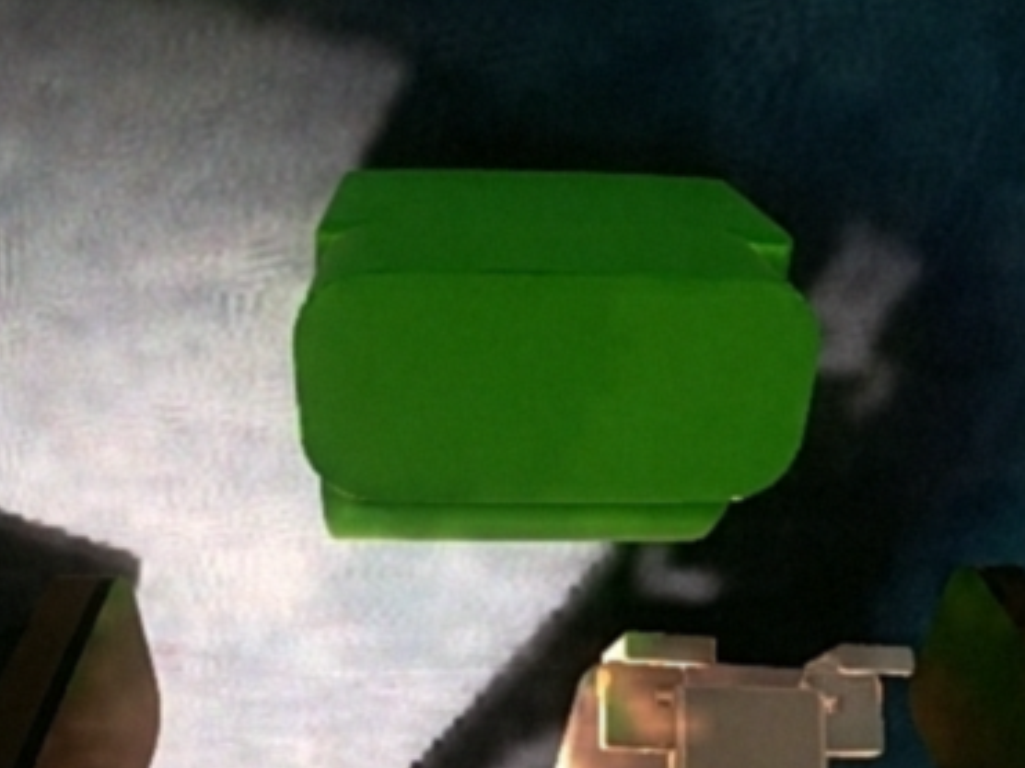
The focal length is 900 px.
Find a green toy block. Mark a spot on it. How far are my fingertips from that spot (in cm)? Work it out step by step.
Where the fingertips would meet: pixel (554, 609), depth ≈ 9.5 cm
Green toy block: pixel (681, 379), depth ≈ 10.2 cm
Forward = object depth − fingertip depth = 10.2 − 9.5 = 0.7 cm
Right of the fingertips ≈ 1.6 cm
Down from the fingertips ≈ -2.5 cm
Total distance = √(forward² + right² + down²) = √(0.7² + 1.6² + (-2.5)²) = 3.0 cm
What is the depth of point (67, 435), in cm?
17.2
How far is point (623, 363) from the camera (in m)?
0.101
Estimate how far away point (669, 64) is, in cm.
13.5
